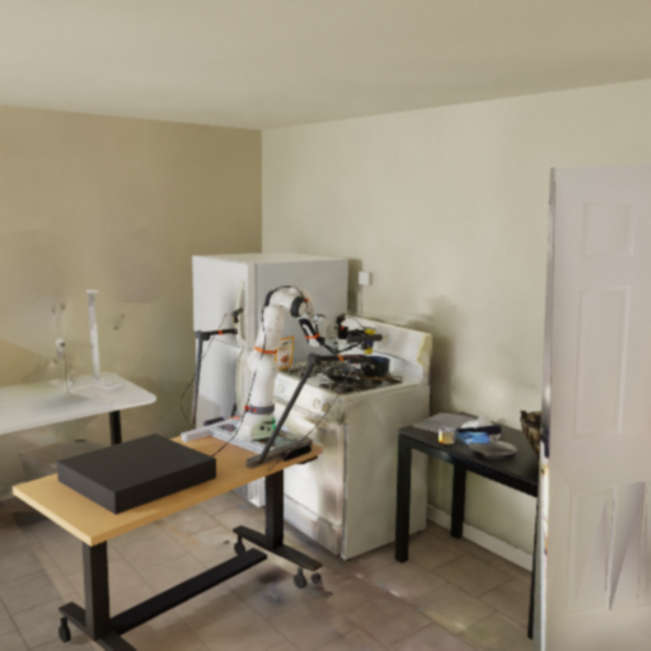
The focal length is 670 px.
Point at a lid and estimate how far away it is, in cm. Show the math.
Location: (488, 452)
Opposite edges: (470, 447), (515, 447)
Span in the image = 515 - 470 = 45 px
Actual span ≈ 21.5 cm
Depth = focal length * actual span / span in the image = 670 * 21.5 / 45 = 320.1 cm
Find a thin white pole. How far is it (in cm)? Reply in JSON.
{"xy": [90, 296], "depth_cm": 413.9}
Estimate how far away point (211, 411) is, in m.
4.400
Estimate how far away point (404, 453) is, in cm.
348.4
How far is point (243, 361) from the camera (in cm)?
397.5
